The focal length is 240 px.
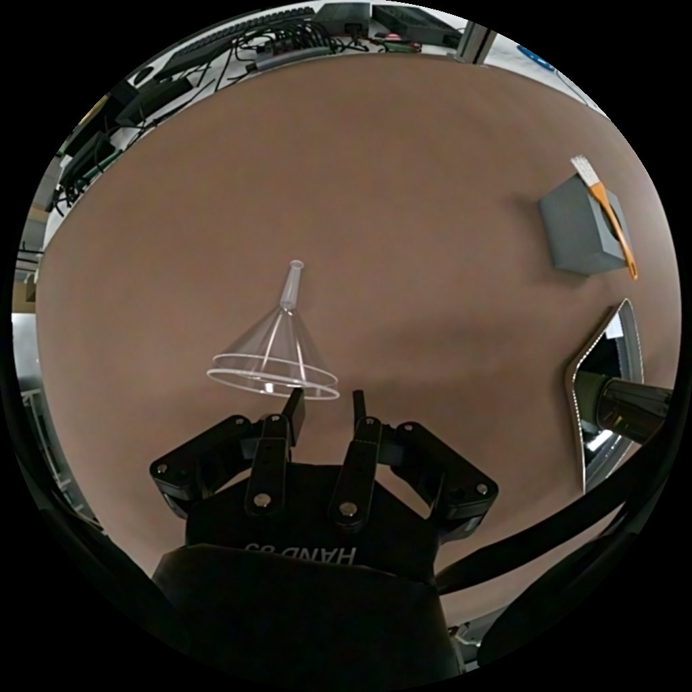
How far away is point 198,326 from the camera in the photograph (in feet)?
0.711

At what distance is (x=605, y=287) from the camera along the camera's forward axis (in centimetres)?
19.3

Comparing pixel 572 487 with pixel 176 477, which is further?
pixel 572 487

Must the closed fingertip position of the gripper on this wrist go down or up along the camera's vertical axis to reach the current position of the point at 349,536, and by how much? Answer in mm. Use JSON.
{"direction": "down", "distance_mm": 16}

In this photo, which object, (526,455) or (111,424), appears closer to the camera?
(526,455)

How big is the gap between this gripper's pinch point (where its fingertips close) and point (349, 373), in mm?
57

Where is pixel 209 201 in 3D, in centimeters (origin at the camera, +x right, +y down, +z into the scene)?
(-15.7, -16.6, 20.9)

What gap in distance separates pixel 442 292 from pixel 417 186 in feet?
0.376

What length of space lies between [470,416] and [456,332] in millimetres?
86

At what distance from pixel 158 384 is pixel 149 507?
246 millimetres

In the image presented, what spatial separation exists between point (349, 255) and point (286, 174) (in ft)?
0.398

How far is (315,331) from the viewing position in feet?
0.697

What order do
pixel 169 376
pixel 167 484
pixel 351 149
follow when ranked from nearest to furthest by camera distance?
pixel 167 484 < pixel 351 149 < pixel 169 376

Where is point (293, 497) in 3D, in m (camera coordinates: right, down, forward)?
(-0.018, 0.051, 0.068)

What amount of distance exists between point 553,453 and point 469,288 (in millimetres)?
252

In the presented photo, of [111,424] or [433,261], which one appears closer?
[433,261]

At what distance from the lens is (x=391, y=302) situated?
20.8 centimetres

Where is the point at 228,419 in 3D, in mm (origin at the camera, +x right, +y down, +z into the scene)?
(-58, 37, 106)

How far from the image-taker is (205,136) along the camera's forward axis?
0.204 m

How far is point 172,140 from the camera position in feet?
0.674

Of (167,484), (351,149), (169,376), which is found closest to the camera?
(167,484)

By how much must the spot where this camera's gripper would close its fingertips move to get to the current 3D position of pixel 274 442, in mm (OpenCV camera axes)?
(-16, 0, -72)

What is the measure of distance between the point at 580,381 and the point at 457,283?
22.4 centimetres

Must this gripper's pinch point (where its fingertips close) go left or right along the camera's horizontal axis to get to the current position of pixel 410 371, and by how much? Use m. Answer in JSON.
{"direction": "right", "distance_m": 0.070}

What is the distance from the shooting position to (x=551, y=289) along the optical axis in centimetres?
20.0

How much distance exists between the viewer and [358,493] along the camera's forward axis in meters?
0.065

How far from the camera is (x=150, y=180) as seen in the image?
0.210 m
